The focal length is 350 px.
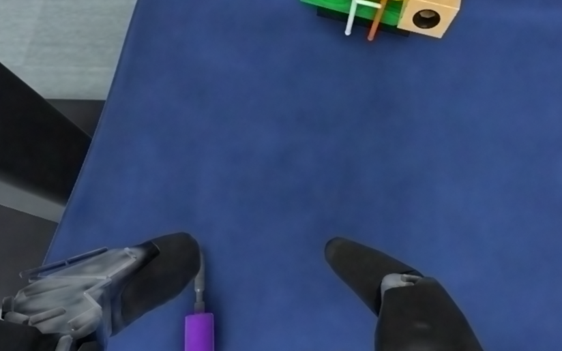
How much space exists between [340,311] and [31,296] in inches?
5.67

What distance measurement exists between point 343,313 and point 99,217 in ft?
0.481

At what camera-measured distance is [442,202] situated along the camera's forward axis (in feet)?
0.676

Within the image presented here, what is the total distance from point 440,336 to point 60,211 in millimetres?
762

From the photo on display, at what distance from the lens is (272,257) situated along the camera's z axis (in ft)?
0.646

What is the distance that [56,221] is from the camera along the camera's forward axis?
778 mm

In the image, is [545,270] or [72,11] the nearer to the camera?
[545,270]

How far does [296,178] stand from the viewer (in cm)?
21.1

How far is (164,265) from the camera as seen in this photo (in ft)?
0.353

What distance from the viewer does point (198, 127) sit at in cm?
22.2

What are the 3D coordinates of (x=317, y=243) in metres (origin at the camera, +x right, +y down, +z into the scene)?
(0.020, 0.038, 0.199)

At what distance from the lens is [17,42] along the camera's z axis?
3.640 feet

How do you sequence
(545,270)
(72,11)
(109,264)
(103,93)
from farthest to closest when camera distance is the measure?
(72,11)
(103,93)
(545,270)
(109,264)

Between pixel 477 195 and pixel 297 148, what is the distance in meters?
0.109

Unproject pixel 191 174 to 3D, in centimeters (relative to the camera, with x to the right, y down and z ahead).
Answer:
(-5.4, -0.1, 21.3)

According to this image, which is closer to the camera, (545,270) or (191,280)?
(191,280)

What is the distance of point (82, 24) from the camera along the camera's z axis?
3.708 feet
